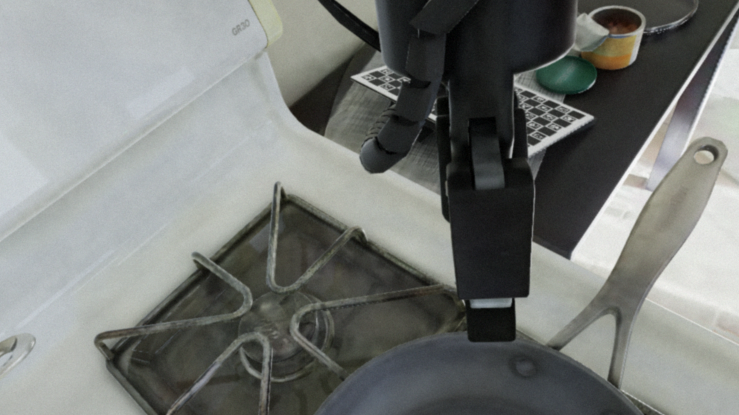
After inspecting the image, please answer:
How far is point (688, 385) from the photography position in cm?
36.3

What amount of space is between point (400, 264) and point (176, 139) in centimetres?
23.9

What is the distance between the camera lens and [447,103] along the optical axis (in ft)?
0.765

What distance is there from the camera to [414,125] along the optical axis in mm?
168

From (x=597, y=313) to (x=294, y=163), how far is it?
0.344 m

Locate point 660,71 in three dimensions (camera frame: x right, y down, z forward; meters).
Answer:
(0.439, -0.206, 0.809)

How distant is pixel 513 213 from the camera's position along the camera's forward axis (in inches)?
6.71

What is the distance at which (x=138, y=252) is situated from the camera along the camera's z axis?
1.653 feet

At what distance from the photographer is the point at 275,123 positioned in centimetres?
57.2

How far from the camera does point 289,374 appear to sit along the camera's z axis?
0.425 m

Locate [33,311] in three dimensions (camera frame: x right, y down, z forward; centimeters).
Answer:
(-28.9, 8.9, 45.9)

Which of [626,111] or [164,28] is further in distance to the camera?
[626,111]

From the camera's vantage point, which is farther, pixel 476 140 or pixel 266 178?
pixel 266 178

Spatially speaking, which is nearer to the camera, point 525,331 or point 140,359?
point 525,331

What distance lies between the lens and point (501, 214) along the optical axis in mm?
171

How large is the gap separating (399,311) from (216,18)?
286mm

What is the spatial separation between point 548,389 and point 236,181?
0.364 m
